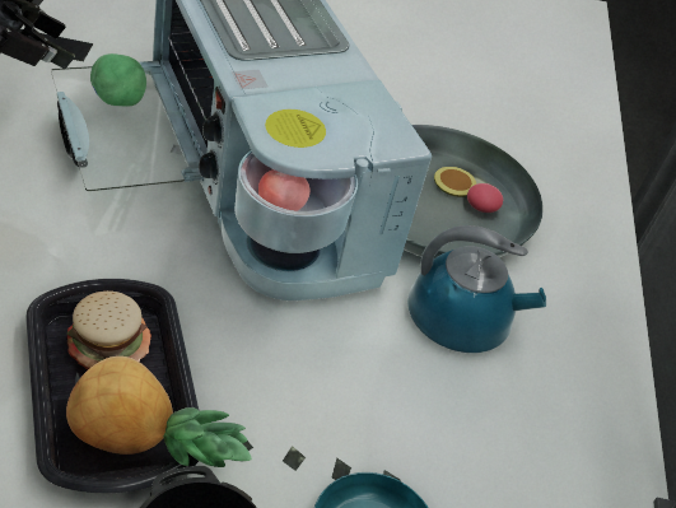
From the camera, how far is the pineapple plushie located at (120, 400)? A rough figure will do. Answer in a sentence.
The distance from the camera to the pineapple plushie located at (120, 400) comes out to 85 cm.

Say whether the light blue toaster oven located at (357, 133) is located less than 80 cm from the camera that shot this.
no

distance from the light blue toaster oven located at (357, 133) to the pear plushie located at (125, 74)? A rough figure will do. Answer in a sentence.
The light blue toaster oven located at (357, 133) and the pear plushie located at (125, 74) sit about 36 cm from each other.

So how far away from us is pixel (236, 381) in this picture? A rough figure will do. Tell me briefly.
Looking through the camera, pixel (236, 381) is about 99 cm away.

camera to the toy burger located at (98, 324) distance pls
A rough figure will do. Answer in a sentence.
From where the picture was taken, the toy burger located at (98, 324) is about 94 cm away.

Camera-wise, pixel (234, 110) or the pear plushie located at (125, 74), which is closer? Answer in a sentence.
Looking at pixel (234, 110) and the pear plushie located at (125, 74), what sits nearer the lens is pixel (234, 110).

